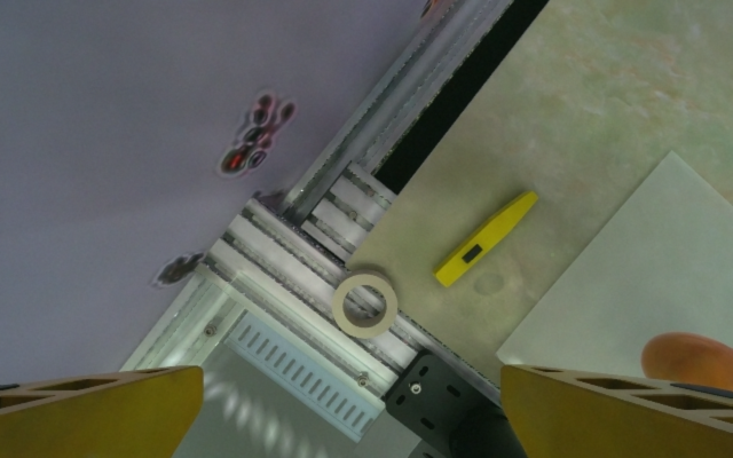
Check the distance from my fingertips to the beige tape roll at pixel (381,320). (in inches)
It's 5.8 in.
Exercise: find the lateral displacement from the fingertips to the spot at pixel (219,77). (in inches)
I'd say 2.7 in left.
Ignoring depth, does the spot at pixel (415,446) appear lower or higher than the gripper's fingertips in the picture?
The spot at pixel (415,446) is lower in the picture.
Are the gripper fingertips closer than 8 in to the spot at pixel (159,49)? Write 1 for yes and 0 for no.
1
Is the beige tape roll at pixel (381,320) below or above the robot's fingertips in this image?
In the image, the beige tape roll at pixel (381,320) is above the robot's fingertips.
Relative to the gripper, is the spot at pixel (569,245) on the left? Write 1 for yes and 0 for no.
0
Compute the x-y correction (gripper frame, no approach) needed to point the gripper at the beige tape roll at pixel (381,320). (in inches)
It's 0.7 in right and 1.4 in down in the gripper's frame.
